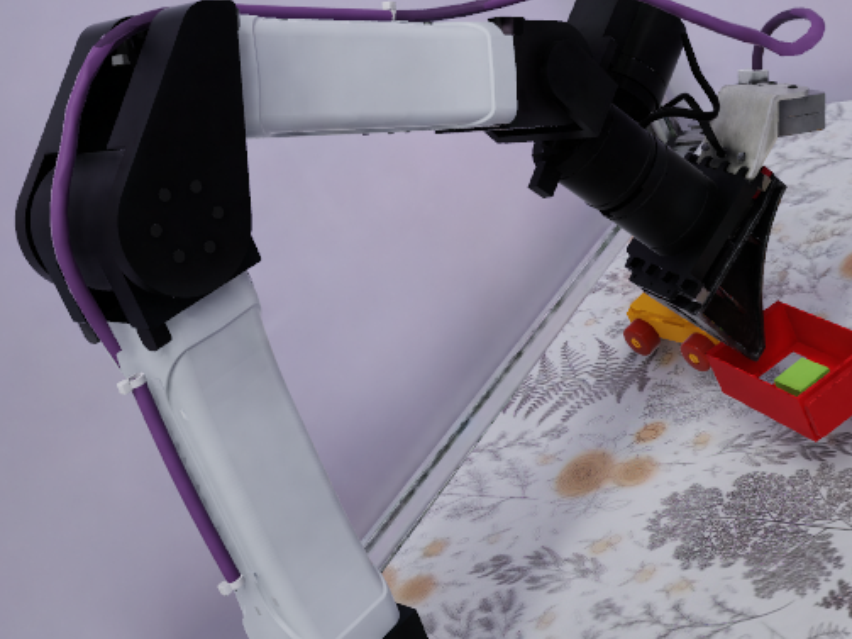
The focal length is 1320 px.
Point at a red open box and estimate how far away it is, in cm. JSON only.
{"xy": [802, 334], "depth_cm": 86.8}
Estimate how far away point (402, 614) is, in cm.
64.2
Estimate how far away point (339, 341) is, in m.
1.066
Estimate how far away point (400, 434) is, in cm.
111.1
